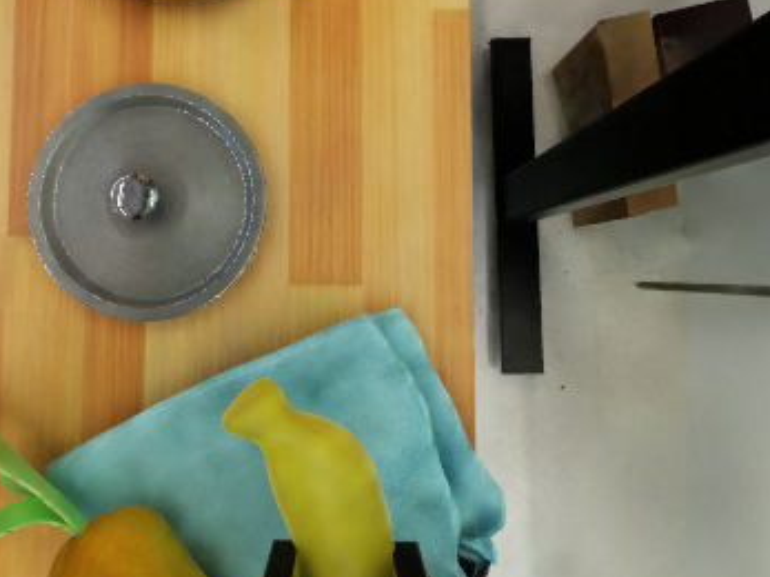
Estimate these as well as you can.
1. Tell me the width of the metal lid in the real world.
98mm
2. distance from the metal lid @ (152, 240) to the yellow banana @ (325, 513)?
121mm
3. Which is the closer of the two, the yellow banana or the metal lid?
the yellow banana
